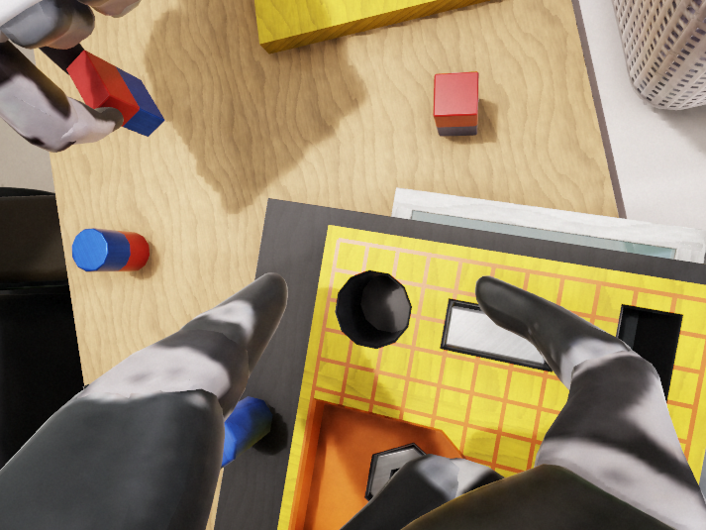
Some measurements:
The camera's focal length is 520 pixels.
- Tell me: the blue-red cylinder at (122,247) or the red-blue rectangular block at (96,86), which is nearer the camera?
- The red-blue rectangular block
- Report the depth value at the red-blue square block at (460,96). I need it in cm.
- 19.8cm
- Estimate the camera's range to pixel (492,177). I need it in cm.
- 22.6cm
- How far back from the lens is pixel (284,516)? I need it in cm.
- 16.1cm
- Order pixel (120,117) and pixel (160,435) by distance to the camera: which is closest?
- Pixel (160,435)
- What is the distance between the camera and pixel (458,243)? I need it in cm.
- 18.5cm
